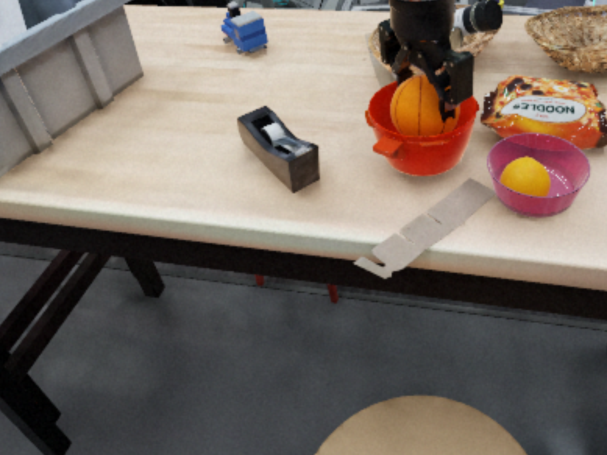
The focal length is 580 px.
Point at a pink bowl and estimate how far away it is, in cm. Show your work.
Pixel: (556, 162)
Edges: (490, 175), (589, 175)
Span in pixels = 589 - 490 = 99 px
True span: about 11.5 cm
Distance from the camera = focal length * true span / span in pixels = 580 * 11.5 / 99 = 67.4 cm
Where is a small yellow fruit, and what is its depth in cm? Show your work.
Pixel: (528, 173)
Edges: (504, 168), (550, 183)
Span in pixels = sqrt((550 - 504)^2 + (183 - 168)^2) = 48 px
True span: about 5.5 cm
Distance from the camera = focal length * true span / span in pixels = 580 * 5.5 / 48 = 66.5 cm
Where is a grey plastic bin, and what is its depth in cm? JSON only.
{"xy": [53, 74], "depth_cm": 85.1}
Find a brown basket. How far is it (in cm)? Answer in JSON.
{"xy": [570, 56], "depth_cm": 87.3}
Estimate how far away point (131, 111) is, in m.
0.931
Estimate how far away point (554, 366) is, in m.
1.608
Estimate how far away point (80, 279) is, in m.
1.556
